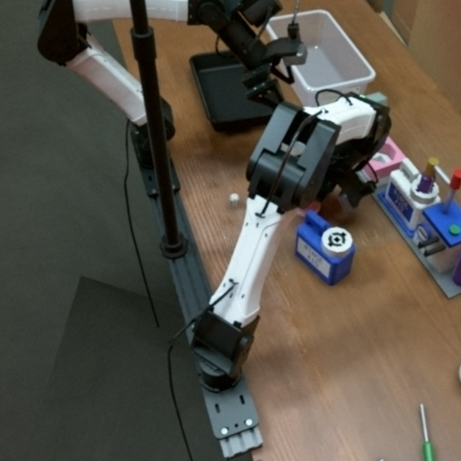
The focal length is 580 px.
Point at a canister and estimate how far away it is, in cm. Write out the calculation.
Location: (315, 240)
Edge pixels: (300, 224), (350, 270)
Apparent size = √((350 − 300)² + (270 − 224)²) = 68 px
Actual size ≈ 13.0 cm
Distance = focal length × actual size ÷ apparent size = 580 × 13.0 ÷ 68 = 110.9 cm
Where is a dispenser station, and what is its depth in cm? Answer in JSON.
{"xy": [445, 242], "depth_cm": 107.3}
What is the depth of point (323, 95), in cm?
136.5
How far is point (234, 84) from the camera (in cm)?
148.0
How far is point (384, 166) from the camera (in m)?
1.23
